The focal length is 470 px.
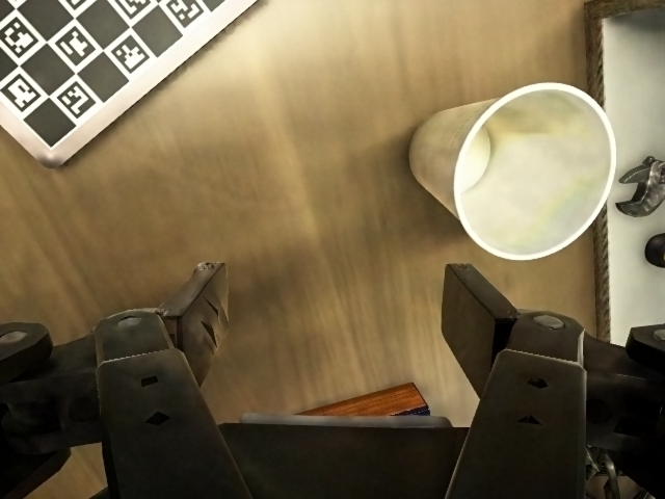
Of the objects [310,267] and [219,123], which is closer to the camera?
[219,123]

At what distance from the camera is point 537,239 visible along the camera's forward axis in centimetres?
26.5

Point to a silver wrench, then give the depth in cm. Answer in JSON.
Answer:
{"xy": [652, 173], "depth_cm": 35.1}

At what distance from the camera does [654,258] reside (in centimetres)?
37.3

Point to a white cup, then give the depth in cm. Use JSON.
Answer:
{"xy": [540, 141], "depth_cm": 28.9}

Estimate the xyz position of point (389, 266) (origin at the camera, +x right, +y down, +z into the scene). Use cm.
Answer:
(4.3, 1.3, 36.0)

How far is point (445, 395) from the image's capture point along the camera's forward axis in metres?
0.409

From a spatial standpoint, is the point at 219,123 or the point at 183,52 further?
the point at 219,123

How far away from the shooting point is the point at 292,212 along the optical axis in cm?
33.2

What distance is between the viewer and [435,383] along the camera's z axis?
403 mm

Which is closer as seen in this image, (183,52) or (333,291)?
(183,52)

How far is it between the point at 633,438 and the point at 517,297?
1.070 feet

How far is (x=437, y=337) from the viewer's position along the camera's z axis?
389 mm

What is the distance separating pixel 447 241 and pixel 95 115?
252 millimetres

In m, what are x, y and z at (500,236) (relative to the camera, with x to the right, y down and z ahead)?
(0.097, -0.008, 0.275)

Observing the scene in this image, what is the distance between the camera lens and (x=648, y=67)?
0.335 metres

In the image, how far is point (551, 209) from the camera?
0.277 metres

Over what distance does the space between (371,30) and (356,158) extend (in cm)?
8.2

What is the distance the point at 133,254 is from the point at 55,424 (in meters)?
0.249
